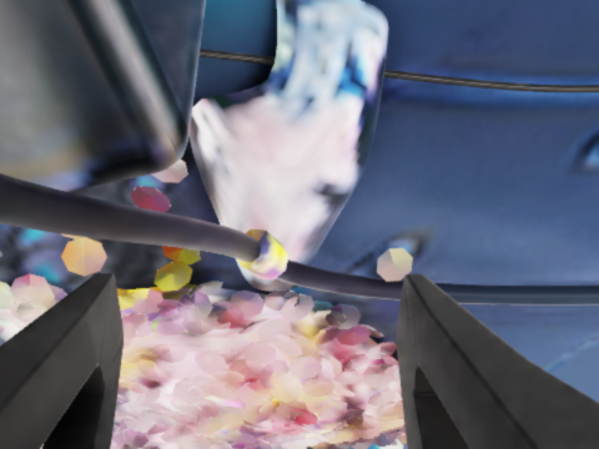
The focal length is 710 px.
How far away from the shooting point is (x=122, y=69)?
2.54 inches

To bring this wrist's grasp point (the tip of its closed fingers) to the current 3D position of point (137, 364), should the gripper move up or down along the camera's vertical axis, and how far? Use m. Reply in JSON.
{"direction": "down", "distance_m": 0.022}

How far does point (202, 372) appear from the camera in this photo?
0.181 metres

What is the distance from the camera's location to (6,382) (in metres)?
0.073

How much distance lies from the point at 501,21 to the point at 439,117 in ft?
0.070

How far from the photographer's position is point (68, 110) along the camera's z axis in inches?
2.64

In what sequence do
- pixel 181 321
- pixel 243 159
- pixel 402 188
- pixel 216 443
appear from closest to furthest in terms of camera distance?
1. pixel 243 159
2. pixel 402 188
3. pixel 181 321
4. pixel 216 443

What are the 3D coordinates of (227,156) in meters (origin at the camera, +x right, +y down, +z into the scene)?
(-0.013, -0.012, 0.128)

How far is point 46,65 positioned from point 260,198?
0.230 feet

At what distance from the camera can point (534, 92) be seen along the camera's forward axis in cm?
13.3

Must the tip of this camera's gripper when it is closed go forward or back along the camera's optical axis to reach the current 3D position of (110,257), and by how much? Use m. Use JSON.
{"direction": "forward", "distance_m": 0.047}

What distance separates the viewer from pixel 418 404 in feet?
0.339

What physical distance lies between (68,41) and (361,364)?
141mm

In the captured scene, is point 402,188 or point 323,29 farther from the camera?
point 402,188

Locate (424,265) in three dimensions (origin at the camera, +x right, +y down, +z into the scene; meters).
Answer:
(0.029, 0.009, 0.168)

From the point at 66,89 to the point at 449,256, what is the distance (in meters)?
0.117

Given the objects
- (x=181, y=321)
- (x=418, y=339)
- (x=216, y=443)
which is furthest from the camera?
(x=216, y=443)

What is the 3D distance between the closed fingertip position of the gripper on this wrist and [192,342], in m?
0.067

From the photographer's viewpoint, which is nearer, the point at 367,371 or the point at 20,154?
the point at 20,154

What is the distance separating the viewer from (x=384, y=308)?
0.588 ft

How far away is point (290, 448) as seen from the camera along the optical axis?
8.16 inches

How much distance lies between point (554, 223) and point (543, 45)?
4.7 centimetres

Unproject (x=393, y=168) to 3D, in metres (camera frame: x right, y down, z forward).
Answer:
(0.019, -0.011, 0.146)

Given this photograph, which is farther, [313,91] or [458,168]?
[458,168]

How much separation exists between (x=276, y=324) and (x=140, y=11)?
11.7 cm

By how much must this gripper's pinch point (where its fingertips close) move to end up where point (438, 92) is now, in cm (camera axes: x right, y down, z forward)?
(3.2, -3.7, 1.7)

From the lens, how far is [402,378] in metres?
0.113
